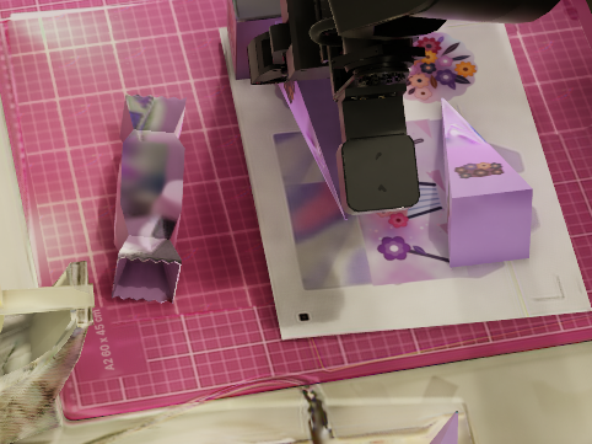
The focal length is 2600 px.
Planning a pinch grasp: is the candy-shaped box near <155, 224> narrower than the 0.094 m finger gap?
Yep.

